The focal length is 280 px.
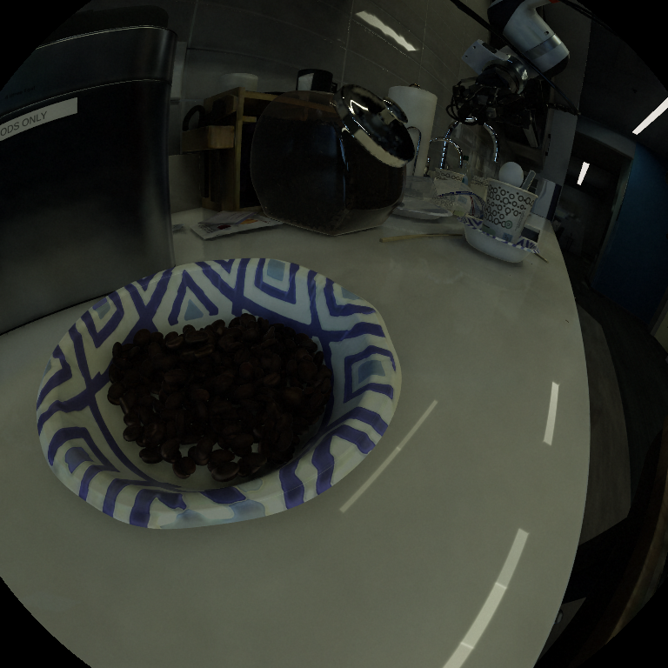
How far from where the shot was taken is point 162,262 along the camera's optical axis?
8.12 inches

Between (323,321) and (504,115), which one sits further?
(504,115)

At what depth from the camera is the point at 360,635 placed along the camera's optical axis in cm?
5.1

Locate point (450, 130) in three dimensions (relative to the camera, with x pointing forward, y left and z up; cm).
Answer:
(85.9, -45.9, 80.3)

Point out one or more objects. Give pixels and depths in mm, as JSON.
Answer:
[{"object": "paper cup", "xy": [510, 215], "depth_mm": 344}, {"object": "paper bowl", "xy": [351, 342], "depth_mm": 123}, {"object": "glass jar", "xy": [330, 170], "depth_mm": 276}]

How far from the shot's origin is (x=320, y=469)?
0.064 metres

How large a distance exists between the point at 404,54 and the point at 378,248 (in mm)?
863

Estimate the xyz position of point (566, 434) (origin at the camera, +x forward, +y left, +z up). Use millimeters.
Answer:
(119, -135, -58)

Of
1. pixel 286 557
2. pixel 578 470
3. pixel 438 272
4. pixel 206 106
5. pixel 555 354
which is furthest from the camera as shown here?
pixel 206 106

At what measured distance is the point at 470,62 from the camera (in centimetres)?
31.9

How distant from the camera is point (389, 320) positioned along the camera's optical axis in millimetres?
194

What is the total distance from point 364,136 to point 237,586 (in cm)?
35.1

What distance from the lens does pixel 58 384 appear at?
2.75 inches

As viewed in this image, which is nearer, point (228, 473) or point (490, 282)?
point (228, 473)

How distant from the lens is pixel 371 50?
0.503 m

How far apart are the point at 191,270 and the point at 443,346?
0.533 feet

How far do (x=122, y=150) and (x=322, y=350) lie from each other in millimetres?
200

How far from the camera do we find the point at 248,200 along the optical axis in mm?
423
